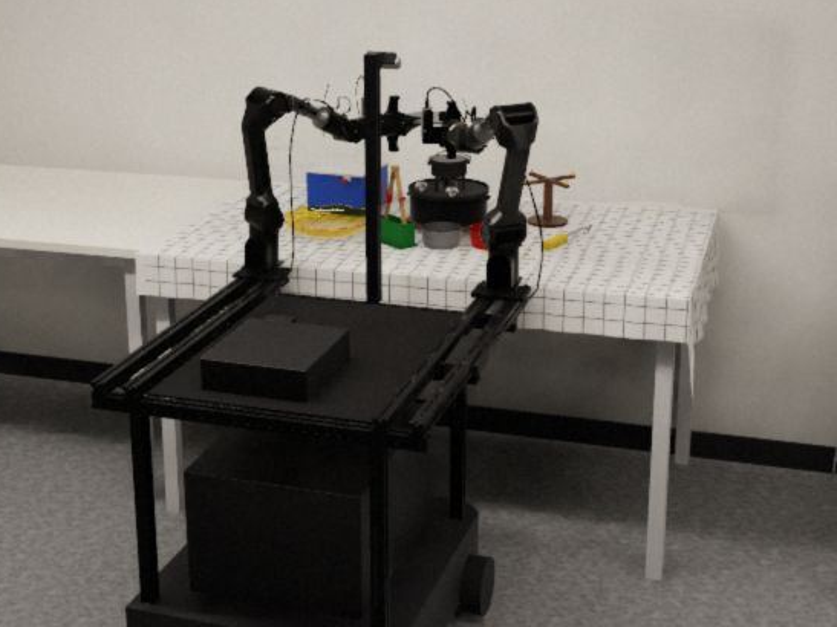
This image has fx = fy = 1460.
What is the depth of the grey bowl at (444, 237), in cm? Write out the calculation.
Physical size ~ 9.7 cm
Opposite edges: (422, 235), (460, 235)
Size in pixels = 460 - 422 = 38 px
Distance = focal length * physical size / size in pixels = 1460 * 9.7 / 38 = 372.7 cm
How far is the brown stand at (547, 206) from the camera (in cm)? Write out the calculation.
Physical size ~ 13.6 cm
Opposite edges: (547, 227), (549, 177)
Size in pixels = sqrt((549 - 547)**2 + (227 - 177)**2) = 50 px
Distance = focal length * physical size / size in pixels = 1460 * 13.6 / 50 = 397.1 cm
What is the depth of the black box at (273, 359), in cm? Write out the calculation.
Physical size ~ 28.4 cm
Opposite edges: (206, 352), (341, 367)
Size in pixels = sqrt((341 - 206)**2 + (367 - 352)**2) = 136 px
Distance = focal length * physical size / size in pixels = 1460 * 28.4 / 136 = 304.9 cm
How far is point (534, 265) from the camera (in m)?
3.623
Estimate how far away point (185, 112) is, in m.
4.541
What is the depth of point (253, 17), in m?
4.380
